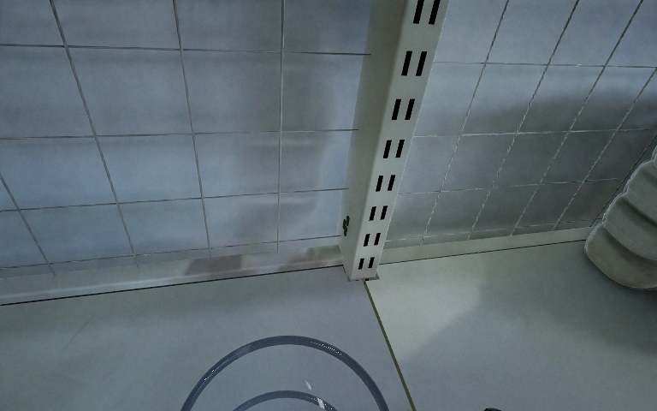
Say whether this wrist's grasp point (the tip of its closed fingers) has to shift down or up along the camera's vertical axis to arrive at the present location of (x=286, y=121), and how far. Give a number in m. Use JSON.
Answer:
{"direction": "up", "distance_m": 0.132}

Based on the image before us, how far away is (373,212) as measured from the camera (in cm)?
33.5

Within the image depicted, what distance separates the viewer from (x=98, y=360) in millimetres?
295

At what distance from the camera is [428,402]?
296 millimetres

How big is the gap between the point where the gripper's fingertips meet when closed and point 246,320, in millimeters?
260

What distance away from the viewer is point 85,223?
35.8 cm

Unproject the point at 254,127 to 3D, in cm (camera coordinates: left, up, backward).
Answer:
(6.7, 7.1, -33.6)

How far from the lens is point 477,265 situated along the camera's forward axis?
1.373 feet

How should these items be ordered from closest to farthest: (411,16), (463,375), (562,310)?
(411,16)
(463,375)
(562,310)

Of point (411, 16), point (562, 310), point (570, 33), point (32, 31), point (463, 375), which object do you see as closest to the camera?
point (411, 16)

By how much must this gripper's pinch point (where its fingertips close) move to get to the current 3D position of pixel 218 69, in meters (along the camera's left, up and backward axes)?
(0.079, 0.163, -0.208)

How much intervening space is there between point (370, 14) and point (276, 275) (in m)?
0.251

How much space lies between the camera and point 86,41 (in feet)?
0.868

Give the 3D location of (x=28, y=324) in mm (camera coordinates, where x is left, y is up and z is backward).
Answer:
(252, -99, -313)

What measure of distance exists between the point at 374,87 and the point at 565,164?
1.054ft

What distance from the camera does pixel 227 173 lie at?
36.0cm

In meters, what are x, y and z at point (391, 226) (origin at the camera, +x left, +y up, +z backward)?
(-0.078, -0.026, -0.464)

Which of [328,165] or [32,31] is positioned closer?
[32,31]

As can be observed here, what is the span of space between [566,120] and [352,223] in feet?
0.905

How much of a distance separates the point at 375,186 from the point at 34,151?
0.281 m

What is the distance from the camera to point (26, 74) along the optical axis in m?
0.269

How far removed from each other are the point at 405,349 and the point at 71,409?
0.854 feet

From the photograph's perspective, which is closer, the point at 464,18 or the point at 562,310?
the point at 464,18

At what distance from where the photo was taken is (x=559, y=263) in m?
0.435

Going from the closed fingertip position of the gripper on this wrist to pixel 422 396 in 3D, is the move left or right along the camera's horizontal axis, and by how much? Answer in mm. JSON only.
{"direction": "right", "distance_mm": 84}

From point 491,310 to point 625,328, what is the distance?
134 millimetres

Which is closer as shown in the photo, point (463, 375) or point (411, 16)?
point (411, 16)
